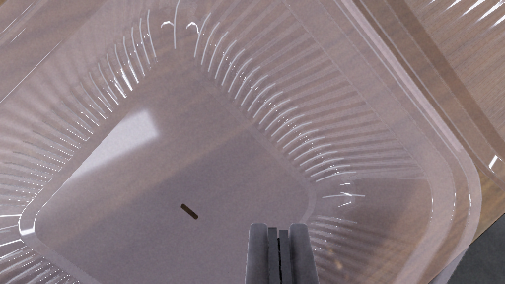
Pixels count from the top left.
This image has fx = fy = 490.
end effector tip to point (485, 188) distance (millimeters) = 160
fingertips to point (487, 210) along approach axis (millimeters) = 94
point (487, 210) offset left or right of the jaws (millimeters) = 109 to the right
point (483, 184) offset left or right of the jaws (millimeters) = 106 to the right
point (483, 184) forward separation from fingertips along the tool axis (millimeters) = 100
